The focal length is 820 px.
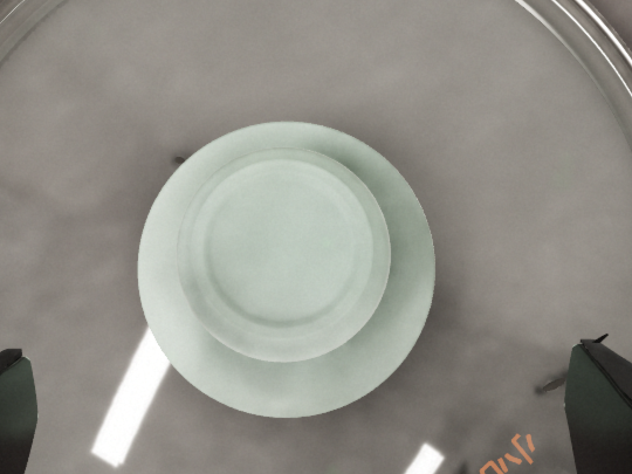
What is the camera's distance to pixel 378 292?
11.3cm

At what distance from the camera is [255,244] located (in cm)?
11.1

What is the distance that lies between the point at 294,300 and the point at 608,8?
0.337 ft

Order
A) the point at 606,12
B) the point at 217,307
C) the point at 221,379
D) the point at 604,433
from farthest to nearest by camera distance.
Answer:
the point at 606,12 → the point at 221,379 → the point at 217,307 → the point at 604,433

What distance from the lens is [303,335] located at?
0.110 m

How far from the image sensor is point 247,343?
0.111 m

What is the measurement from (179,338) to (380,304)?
3.3 cm

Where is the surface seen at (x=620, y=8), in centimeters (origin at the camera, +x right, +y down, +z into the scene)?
(6.3, -4.7, 17.1)

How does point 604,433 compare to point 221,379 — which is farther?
point 221,379

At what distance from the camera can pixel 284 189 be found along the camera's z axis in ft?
0.370

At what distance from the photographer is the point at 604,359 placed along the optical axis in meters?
0.087

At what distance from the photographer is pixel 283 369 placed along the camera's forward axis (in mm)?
132

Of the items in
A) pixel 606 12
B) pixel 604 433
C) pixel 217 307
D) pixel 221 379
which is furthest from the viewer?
pixel 606 12

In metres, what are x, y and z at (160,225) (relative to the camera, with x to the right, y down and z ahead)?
(-0.026, -0.002, 0.137)

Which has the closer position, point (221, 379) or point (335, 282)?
point (335, 282)

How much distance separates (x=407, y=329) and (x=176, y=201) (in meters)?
0.044

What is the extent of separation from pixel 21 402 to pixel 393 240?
0.220 ft

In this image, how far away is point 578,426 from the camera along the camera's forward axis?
8.9 cm

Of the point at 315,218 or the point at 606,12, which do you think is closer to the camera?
the point at 315,218

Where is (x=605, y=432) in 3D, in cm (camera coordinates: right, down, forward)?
(2.8, 1.9, 8.1)

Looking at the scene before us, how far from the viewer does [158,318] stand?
135mm

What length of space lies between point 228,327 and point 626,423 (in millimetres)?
53

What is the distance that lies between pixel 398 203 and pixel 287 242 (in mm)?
32
